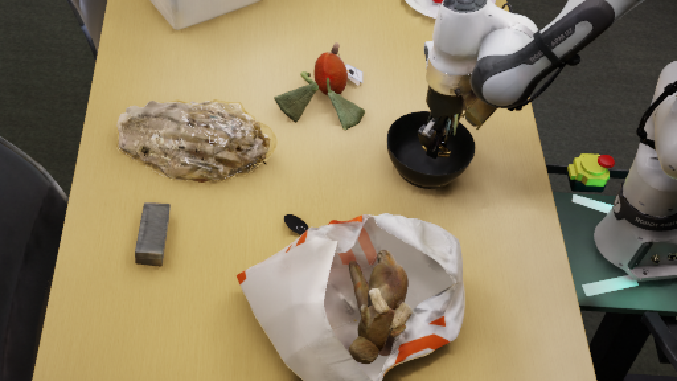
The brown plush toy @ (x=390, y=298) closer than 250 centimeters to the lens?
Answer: yes
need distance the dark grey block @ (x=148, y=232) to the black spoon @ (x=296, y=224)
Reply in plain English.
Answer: Approximately 27 centimeters.
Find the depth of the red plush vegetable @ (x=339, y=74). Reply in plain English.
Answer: It's about 199 centimeters away.
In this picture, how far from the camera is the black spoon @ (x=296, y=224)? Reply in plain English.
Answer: Its depth is about 179 centimeters.
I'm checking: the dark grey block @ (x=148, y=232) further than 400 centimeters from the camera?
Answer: no
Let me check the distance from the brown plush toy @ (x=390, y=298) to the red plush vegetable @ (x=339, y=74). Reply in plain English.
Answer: The distance is about 59 centimeters.
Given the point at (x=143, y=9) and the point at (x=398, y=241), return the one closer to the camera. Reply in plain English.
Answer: It looks like the point at (x=398, y=241) is nearer.
